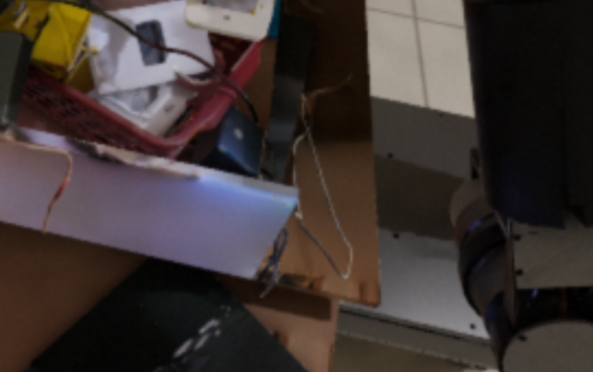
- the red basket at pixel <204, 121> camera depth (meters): 0.460
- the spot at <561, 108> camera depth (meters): 0.230
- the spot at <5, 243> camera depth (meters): 0.607
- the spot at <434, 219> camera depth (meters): 1.216
